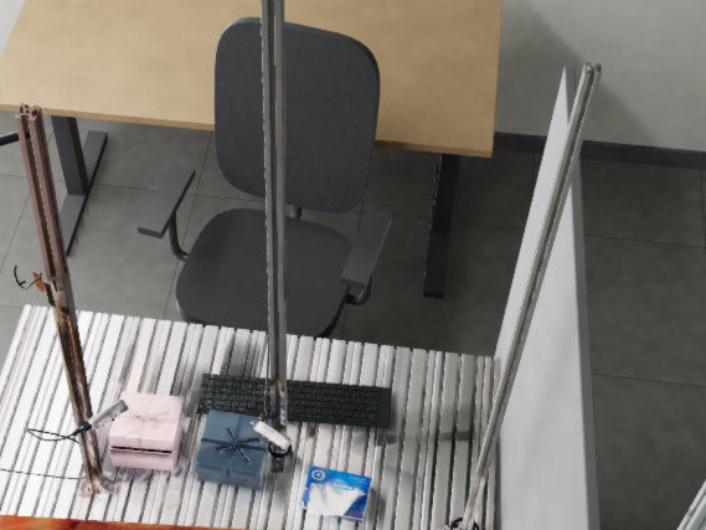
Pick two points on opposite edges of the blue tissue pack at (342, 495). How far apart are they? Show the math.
Physical size ~ 14.3 cm
Opposite edges: (304, 488), (367, 500)
Apparent size = sqrt((367 - 304)**2 + (500 - 488)**2) = 64 px
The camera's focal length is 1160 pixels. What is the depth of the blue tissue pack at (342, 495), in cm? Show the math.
Distance = focal length * physical size / apparent size = 1160 * 14.3 / 64 = 259.2 cm
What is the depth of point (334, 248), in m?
3.407
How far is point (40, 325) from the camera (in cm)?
291.9
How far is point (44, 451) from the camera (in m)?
2.709
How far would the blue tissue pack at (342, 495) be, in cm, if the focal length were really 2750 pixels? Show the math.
Distance = focal length * physical size / apparent size = 2750 * 14.3 / 64 = 614.5 cm
